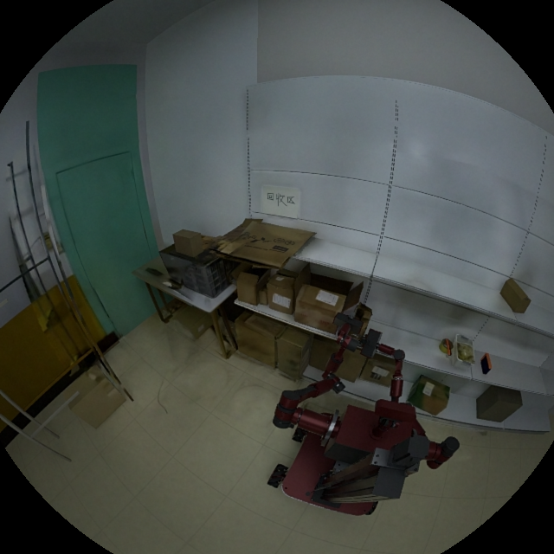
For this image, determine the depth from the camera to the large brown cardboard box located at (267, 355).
Roughly 1.74 meters
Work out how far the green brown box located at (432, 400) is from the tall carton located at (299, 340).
Roughly 1.16 meters
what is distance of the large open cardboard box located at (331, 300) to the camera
Roughly 1.32 meters
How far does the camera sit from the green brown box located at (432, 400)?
Roughly 1.20 meters
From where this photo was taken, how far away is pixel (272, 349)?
Roughly 1.66 meters
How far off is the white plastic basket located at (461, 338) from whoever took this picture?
Roughly 1.12 meters
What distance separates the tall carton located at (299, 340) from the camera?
Roughly 1.49 meters
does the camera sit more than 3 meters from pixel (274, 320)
No
